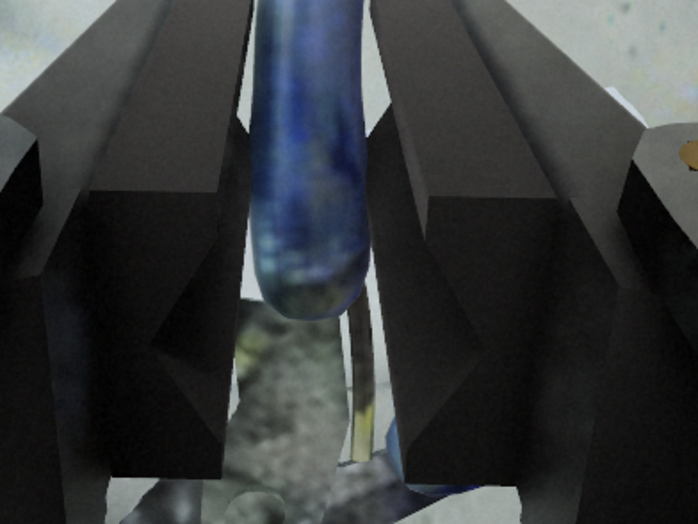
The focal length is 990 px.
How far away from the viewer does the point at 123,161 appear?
0.061 m

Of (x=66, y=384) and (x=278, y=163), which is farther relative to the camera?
(x=278, y=163)

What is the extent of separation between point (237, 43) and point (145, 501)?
0.061 m

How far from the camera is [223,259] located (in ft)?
0.277

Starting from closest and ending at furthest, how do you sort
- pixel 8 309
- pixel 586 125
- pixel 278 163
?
pixel 8 309 → pixel 586 125 → pixel 278 163

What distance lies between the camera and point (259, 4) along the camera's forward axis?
10.6cm

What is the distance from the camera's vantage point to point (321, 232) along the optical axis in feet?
0.351

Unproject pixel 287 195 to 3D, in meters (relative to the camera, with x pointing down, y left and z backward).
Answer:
(-0.007, 0.007, -0.106)

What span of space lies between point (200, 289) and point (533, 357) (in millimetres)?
26

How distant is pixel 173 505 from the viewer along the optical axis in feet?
0.391

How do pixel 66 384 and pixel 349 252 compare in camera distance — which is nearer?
pixel 66 384

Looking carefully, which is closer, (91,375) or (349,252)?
(91,375)

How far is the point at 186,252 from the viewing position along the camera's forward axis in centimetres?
6.0

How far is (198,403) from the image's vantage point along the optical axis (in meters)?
0.066

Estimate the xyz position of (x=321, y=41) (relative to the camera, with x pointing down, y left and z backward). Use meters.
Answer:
(-0.023, 0.003, -0.105)

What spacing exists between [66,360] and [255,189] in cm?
5.7

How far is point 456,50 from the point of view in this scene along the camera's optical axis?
84 millimetres

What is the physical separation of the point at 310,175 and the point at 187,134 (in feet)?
0.134

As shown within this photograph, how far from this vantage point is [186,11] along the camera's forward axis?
0.093 meters

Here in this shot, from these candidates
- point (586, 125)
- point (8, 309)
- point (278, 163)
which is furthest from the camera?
point (278, 163)

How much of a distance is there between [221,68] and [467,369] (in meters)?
0.031

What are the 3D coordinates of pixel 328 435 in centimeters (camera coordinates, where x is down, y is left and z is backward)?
(1.9, 0.2, -11.4)

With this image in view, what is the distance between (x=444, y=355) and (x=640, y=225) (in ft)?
0.076
